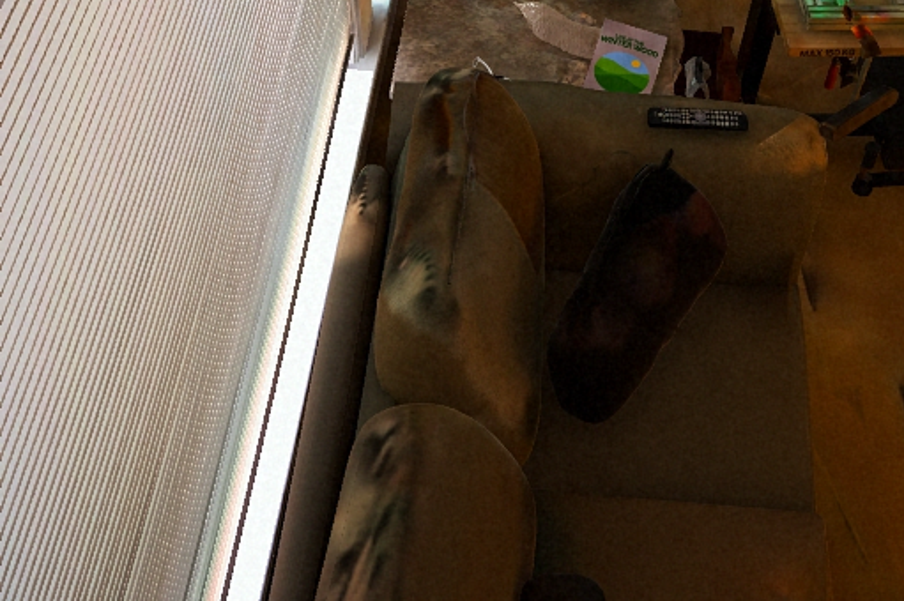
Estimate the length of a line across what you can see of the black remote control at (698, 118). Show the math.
Real size ≈ 20.9 cm
Opposite edges: (647, 117), (748, 120)
Apparent size = √((748 - 647)² + (120 - 117)²) = 101 px
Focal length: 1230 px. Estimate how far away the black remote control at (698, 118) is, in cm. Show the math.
Distance = focal length · real size / apparent size = 1230 · 20.9 / 101 = 254.5 cm
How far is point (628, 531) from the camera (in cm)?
227.0
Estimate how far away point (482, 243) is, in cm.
218.1
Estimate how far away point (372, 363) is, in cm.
213.3
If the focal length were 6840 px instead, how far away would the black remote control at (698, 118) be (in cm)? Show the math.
Distance = focal length · real size / apparent size = 6840 · 20.9 / 101 = 1415.4 cm
